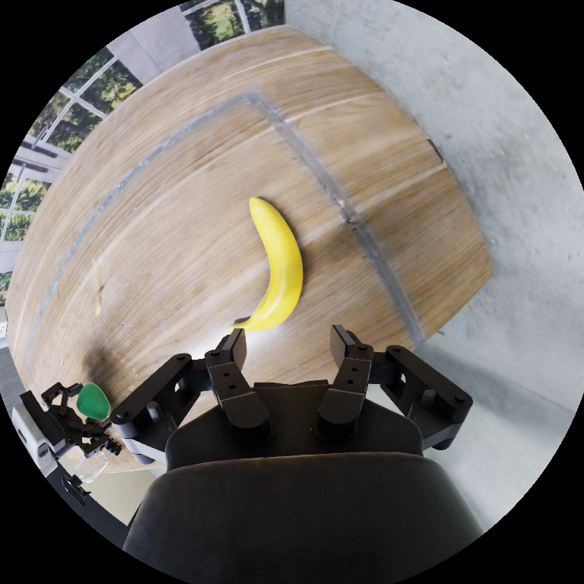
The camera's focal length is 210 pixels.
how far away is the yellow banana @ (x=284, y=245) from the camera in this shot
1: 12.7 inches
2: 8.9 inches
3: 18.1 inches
2
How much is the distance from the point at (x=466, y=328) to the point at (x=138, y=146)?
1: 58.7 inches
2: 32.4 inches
2
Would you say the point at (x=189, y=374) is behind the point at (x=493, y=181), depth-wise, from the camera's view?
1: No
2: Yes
1
